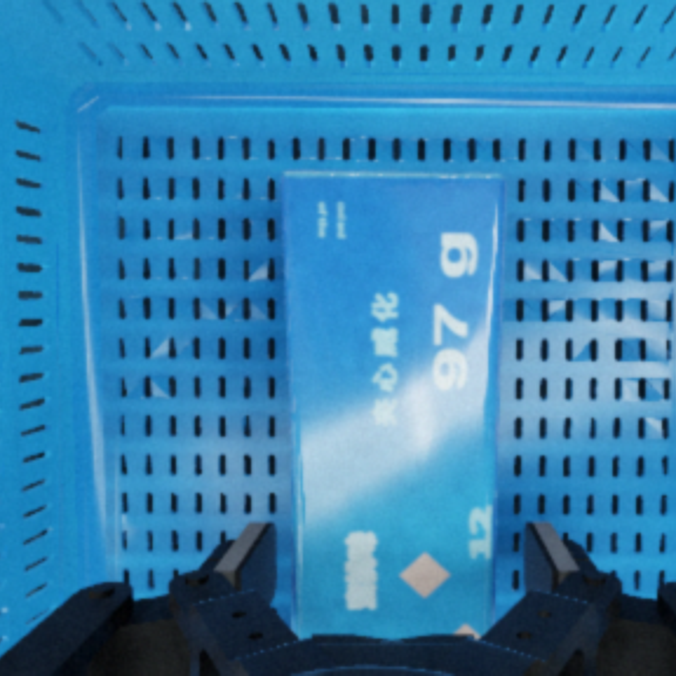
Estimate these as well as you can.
Question: What direction, left or right, puts the gripper in line with the blue basket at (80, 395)? Reply in plain English.
Answer: It's left for the blue basket.

Question: Tell me the sideways offset of the point at (200, 113) relative to the end effector. Answer in mm. Reply in plain English.
Answer: 59 mm to the left or so.

Question: How far is the point at (219, 454) from the end effector fingertips (mm)? Reply in plain English.
Answer: 63 mm.

Question: so is the point at (573, 221) left of the tool tip or what
Answer: No

Question: Checking: how far is the point at (573, 221) from my camera right now (mm)? Reply in plain English.
Answer: Depth: 200 mm.

Question: Distance from the jaw tips to the blue basket along the approach axis (mm)? Reply in plain English.
Answer: 10 mm ahead.

